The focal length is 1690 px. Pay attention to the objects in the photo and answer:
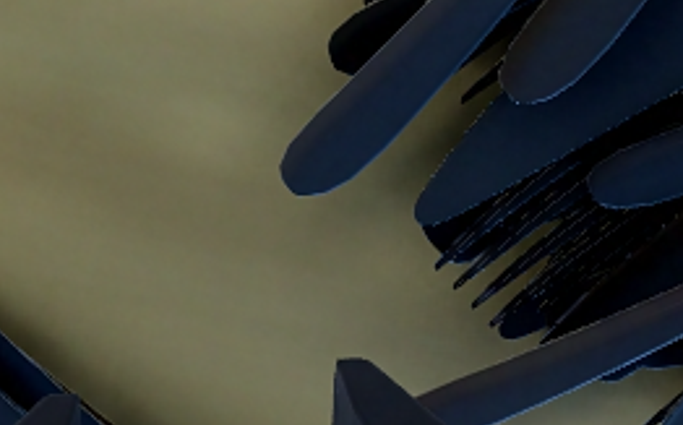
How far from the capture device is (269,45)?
0.831ft

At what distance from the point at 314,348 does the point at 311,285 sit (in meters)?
0.015

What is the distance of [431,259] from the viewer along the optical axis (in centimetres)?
28.4

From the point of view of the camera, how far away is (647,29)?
0.792 ft

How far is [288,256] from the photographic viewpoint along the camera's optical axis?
0.921 feet

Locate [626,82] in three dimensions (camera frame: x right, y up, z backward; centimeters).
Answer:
(4.1, 1.9, -24.7)

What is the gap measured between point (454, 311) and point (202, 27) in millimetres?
73

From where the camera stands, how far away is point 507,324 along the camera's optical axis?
0.292 meters

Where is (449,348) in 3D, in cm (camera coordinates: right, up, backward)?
(1.9, -2.4, -29.8)

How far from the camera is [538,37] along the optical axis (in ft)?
0.739

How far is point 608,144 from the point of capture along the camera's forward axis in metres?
0.261

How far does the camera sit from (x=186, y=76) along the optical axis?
255 millimetres

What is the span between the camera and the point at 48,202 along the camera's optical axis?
0.268 metres

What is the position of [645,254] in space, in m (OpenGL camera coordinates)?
(0.046, -0.006, -0.264)

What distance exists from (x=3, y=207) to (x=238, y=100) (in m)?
0.042
